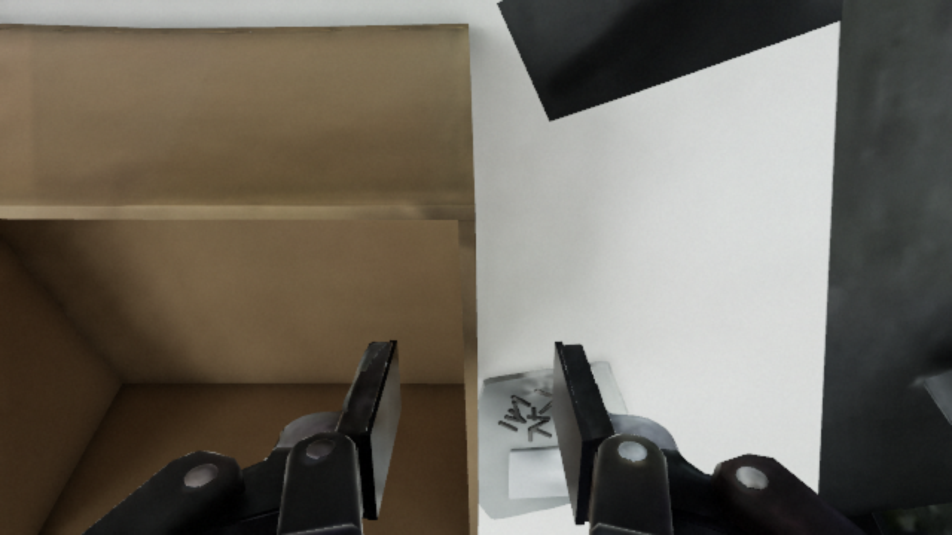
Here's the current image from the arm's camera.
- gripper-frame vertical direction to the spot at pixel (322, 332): Down
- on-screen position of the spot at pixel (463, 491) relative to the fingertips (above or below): Below
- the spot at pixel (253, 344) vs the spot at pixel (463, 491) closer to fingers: The spot at pixel (463, 491)
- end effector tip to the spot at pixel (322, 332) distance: 201mm
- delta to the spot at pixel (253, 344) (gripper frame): 134mm to the left, then 87mm down, then 167mm forward
